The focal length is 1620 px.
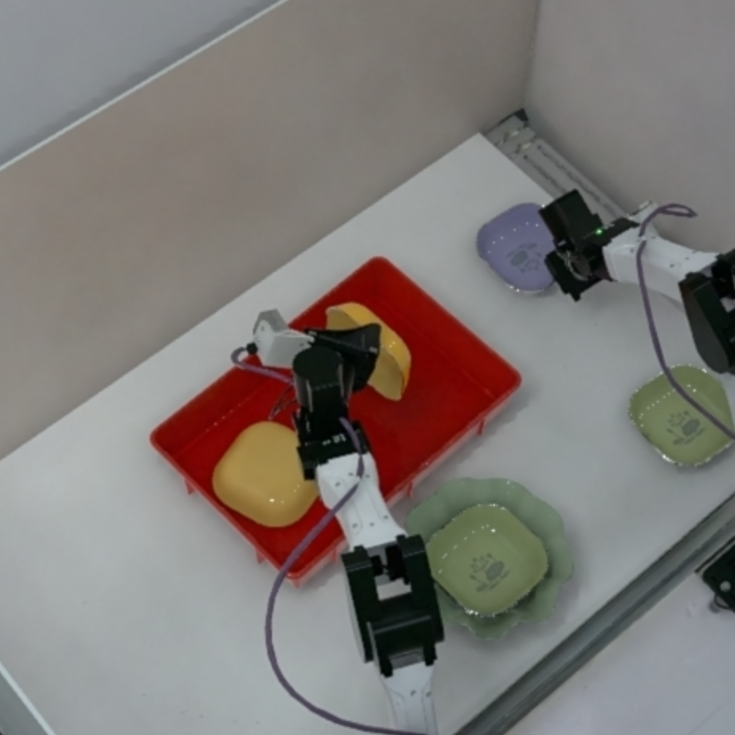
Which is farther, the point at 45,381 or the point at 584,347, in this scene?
the point at 584,347

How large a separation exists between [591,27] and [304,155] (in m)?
0.457

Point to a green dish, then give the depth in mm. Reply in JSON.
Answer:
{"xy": [462, 551], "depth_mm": 2154}

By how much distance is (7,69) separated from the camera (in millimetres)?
1882

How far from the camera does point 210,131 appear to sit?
2036 mm

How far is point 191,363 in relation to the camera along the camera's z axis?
232.2 cm

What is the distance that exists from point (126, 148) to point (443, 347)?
598 millimetres

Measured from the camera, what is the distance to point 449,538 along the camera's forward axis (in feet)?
7.055

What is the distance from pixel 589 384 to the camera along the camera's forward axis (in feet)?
7.573

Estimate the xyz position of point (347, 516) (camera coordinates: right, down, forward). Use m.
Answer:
(-0.022, 0.164, 1.790)

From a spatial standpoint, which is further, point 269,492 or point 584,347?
point 584,347

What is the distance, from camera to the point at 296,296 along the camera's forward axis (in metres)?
2.382

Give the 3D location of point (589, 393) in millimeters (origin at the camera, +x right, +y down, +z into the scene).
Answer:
(316, 37, 2300)

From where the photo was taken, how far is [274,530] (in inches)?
85.98

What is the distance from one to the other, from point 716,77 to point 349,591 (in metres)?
0.893

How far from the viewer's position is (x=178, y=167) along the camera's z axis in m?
2.045

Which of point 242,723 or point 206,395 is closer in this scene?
point 242,723

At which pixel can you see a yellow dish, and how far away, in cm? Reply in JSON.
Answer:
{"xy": [274, 470], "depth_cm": 219.0}

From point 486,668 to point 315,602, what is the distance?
0.239 meters
